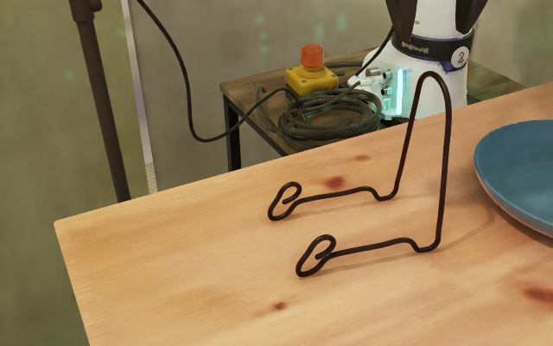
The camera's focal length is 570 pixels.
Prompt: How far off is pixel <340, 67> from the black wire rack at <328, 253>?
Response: About 796 millimeters

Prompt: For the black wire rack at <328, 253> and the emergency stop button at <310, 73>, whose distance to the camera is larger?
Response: The emergency stop button

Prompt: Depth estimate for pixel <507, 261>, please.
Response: About 442 millimeters

